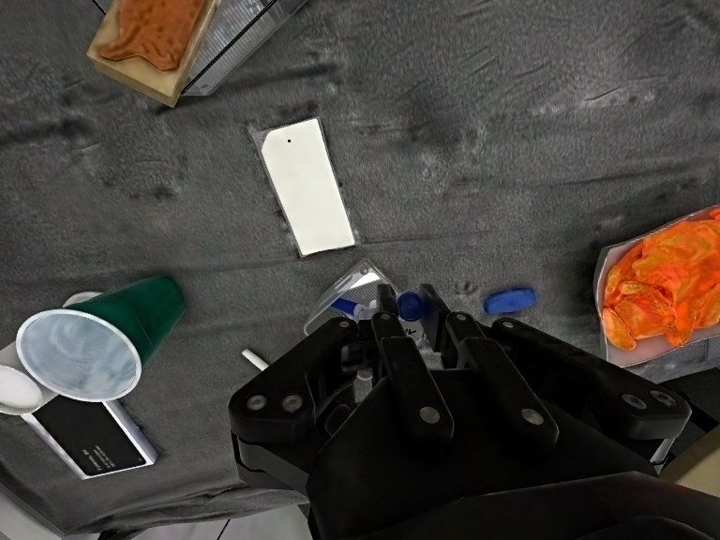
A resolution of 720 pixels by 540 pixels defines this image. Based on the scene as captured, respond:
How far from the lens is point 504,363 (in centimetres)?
9.1

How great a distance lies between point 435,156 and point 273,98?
0.589 ft

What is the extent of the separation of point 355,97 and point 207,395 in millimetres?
444

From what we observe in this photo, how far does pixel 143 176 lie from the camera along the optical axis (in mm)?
313

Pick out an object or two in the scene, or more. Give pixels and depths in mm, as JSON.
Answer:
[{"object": "green cup", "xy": [65, 363], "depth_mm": 277}, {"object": "white flat rectangle", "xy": [308, 215], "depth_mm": 326}]

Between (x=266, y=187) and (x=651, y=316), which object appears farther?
(x=651, y=316)

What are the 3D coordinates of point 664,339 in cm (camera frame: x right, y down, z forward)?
(40.0, 9.2, 37.8)

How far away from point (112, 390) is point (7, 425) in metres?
0.347

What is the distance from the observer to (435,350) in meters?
0.141

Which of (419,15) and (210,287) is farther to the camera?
(210,287)

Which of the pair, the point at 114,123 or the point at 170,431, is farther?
the point at 170,431

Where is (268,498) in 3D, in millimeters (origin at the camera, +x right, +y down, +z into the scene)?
(-159, 397, 501)

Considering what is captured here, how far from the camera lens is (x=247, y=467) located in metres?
0.081

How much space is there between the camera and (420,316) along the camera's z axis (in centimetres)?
15.4

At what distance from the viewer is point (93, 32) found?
265mm

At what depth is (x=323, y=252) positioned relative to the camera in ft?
1.161

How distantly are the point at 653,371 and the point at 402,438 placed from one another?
0.603 m

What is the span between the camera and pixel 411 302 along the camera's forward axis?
15.6 centimetres
